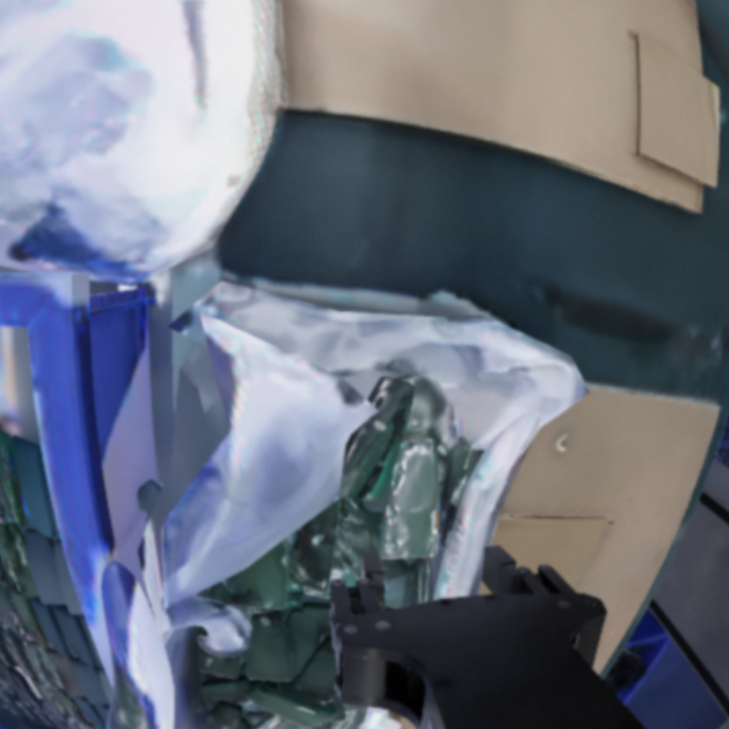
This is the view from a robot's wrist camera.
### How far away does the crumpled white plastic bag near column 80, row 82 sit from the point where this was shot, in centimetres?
17.7

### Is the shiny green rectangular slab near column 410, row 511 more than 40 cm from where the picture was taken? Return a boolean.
false

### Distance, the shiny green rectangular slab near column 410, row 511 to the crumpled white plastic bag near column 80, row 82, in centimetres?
31.7

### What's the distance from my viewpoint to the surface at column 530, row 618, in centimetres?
11.5

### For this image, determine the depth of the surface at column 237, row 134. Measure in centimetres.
19.9

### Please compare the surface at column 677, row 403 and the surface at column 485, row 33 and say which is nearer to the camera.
surface at column 485, row 33

